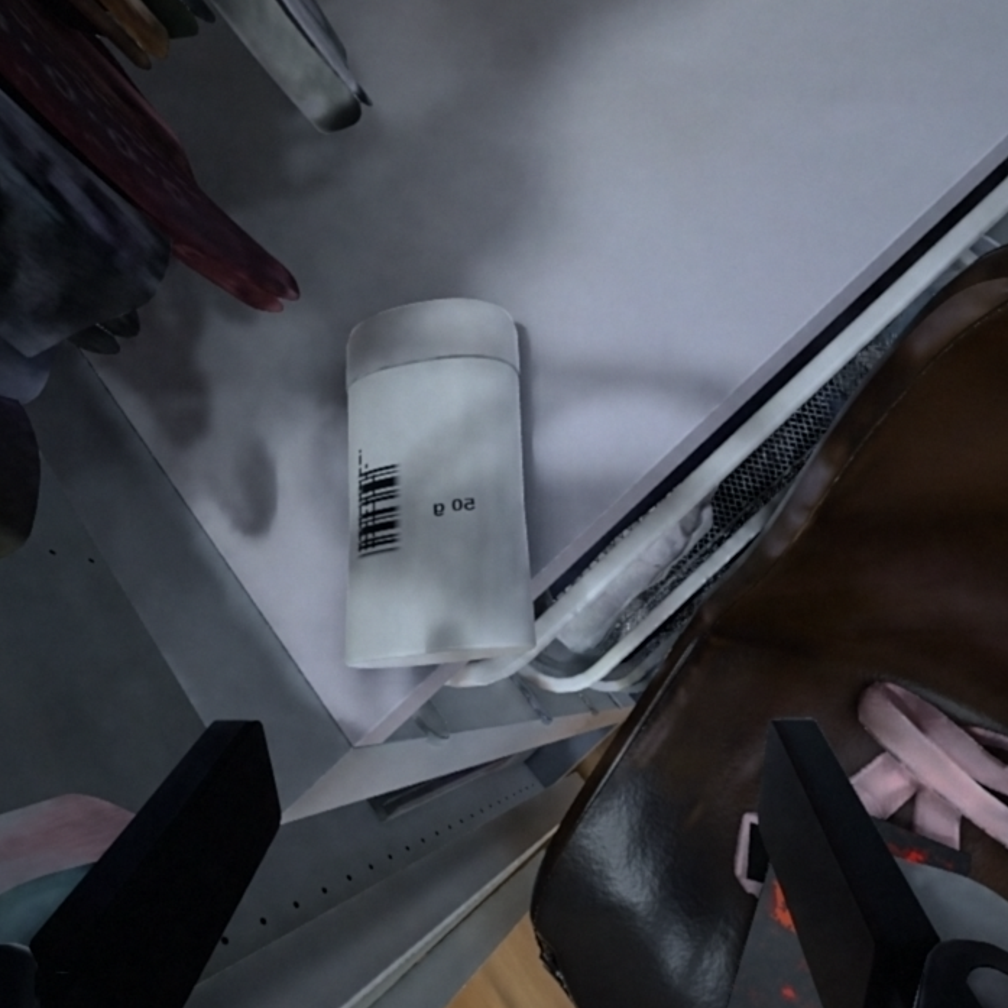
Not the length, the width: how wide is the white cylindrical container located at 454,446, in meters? 0.053 m
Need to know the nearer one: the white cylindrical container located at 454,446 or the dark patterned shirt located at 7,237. the dark patterned shirt
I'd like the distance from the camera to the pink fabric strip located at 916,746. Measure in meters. 0.535 m
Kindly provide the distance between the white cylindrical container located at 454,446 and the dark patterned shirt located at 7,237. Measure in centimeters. 10.6 cm
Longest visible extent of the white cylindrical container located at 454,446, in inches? 4.4 in
